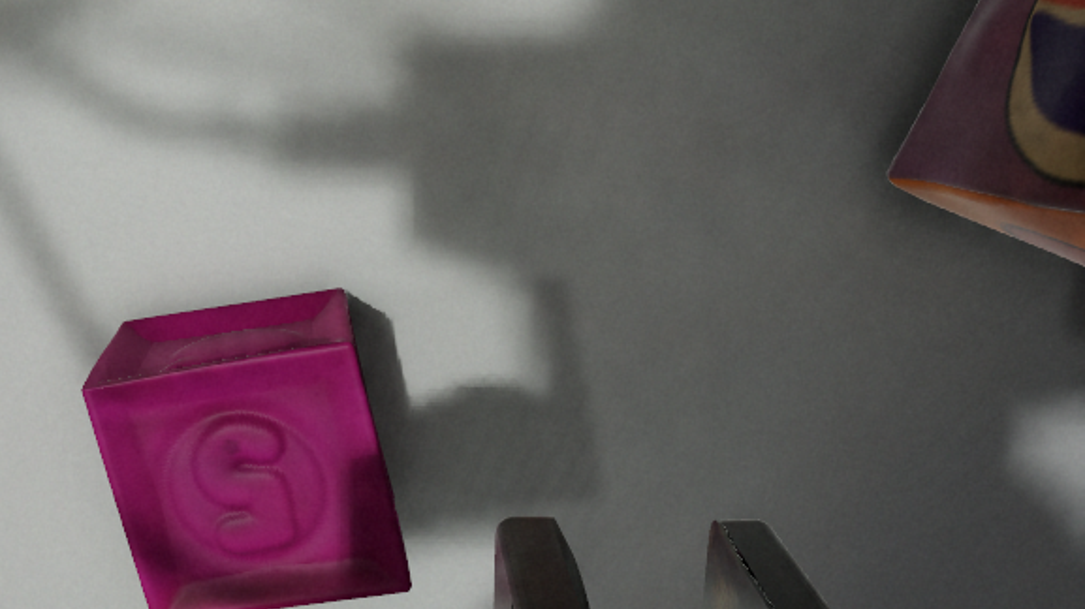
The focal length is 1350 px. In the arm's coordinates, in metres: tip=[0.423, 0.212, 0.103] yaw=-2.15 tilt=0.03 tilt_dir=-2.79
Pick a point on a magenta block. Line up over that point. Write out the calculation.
Magenta block: pixel (230, 508)
Spot straight below the gripper: (498, 292)
Gap right in the picture ≈ -0.059 m
Gap up in the picture ≈ -0.032 m
Picture right, in the arm's axes = (cos(yaw), sin(yaw)) = (cos(-2.15), sin(-2.15)) = (-0.547, -0.837)
Picture up, in the arm's axes = (-sin(yaw), cos(yaw)) = (0.837, -0.547)
Move = gap right · picture right + gap up · picture up = -0.059 · (-0.547, -0.837) + (-0.032) · (0.837, -0.547) = (0.005, 0.067) m
Goal = tip + move = (0.423, 0.212) + (0.005, 0.067) = (0.428, 0.279) m
Length of the move = √(0.005² + 0.067²) = 0.067 m
Lined up before moving (within 0.02 m)? 0.067 ≥ 0.02, so no
